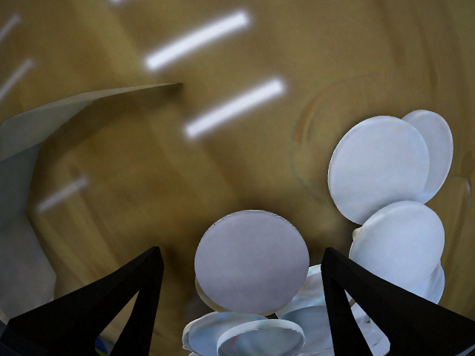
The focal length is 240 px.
* **the point at (450,93) left-right relation to gripper:** right
* **planar TCP move to the point at (179,180) (cm; use signs: + is left and up):** [2.8, 3.5]
* **the point at (397,7) from fingertips, gripper axes (cm; positive means left and up and forward):** [-7.4, 12.1, 2.4]
* **wrist frame vert delta from the gripper axis to the point at (450,93) (cm; positive means up):** 8.4
* **TCP to the point at (450,93) along tool axis (cm):** 2.5
* **the point at (179,180) along-axis offset from the jaw tips (cm):** 1.1
